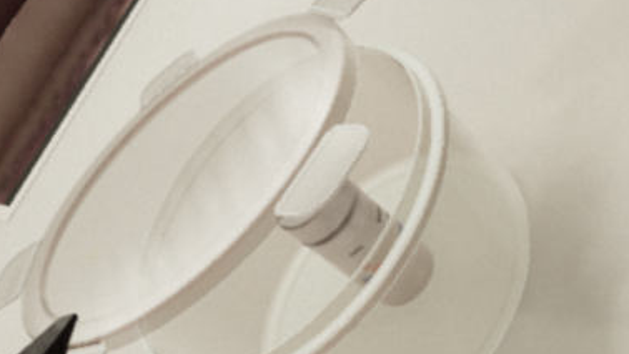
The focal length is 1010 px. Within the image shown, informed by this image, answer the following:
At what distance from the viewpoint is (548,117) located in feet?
1.393

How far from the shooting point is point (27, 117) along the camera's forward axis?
87.5 centimetres

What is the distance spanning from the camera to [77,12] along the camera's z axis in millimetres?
907

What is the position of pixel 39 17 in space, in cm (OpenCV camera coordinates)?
(-24.4, -14.2, 88.7)

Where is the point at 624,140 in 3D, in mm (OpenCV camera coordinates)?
(119, -14, 388)

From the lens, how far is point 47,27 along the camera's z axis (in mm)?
892

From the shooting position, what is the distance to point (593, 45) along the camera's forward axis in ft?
1.412

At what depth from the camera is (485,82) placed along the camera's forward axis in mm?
467

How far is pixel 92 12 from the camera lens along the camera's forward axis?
0.914m

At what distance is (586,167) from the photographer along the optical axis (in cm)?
39.4

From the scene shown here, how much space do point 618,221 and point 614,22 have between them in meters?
0.104

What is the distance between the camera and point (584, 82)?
1.382ft

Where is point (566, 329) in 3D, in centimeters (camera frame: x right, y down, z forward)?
(8.9, 5.4, 35.7)

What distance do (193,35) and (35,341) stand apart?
1.368ft
